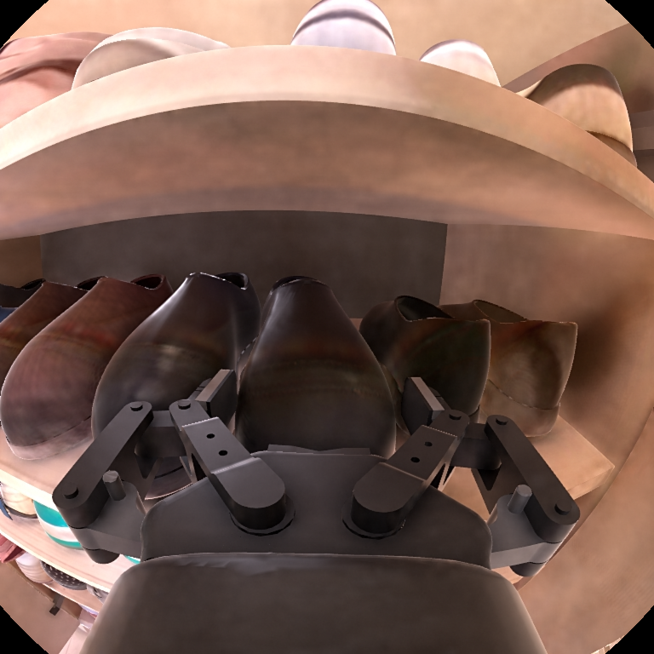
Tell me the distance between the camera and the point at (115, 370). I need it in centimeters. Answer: 12.3 cm.
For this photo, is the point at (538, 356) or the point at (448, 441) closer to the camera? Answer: The point at (448, 441).
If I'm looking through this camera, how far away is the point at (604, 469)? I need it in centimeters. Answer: 11.7 cm.
